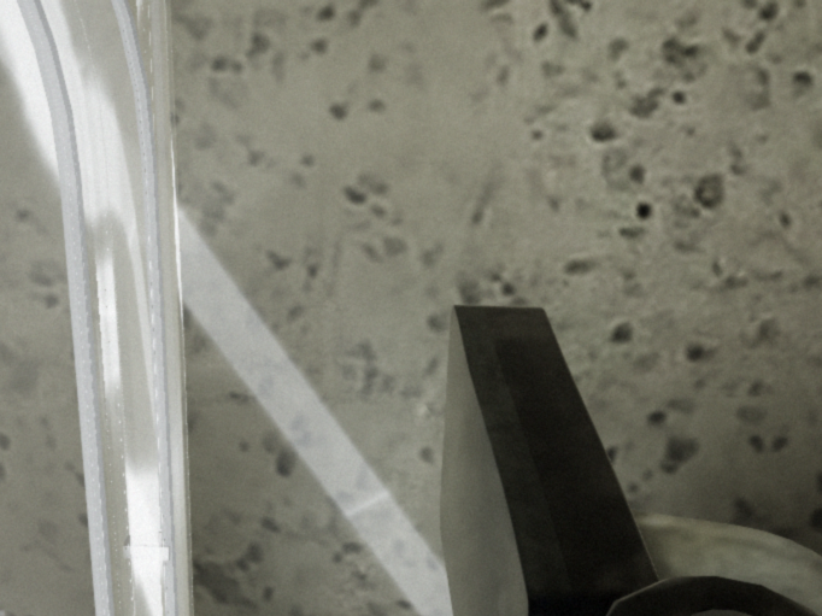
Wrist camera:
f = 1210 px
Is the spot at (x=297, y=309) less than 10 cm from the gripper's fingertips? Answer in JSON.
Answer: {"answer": true}
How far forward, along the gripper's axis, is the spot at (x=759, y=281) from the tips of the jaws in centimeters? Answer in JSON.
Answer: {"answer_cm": 6.2}
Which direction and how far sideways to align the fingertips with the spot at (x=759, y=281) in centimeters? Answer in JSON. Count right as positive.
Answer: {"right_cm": 7.3}
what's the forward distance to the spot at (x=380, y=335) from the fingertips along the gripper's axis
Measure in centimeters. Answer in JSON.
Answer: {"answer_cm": 6.9}
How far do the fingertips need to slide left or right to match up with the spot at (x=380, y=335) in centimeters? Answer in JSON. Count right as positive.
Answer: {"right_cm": 2.2}
